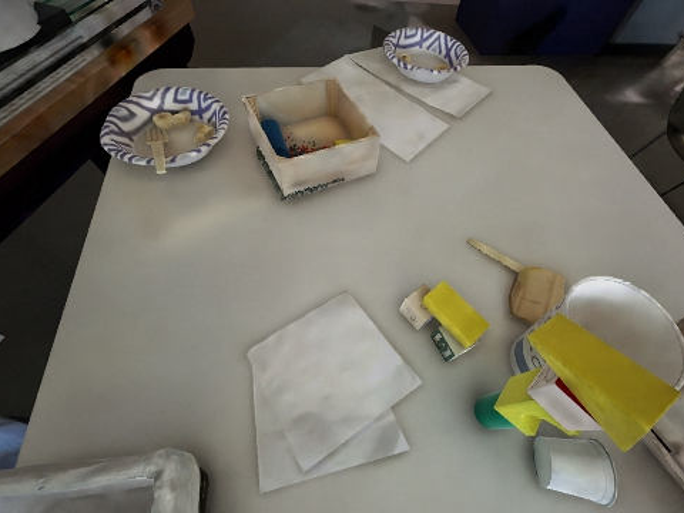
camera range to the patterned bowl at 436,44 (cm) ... 57.4
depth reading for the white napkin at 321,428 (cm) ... 27.6
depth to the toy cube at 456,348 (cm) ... 28.2
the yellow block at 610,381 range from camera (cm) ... 13.7
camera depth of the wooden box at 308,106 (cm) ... 45.7
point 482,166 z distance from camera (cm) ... 44.3
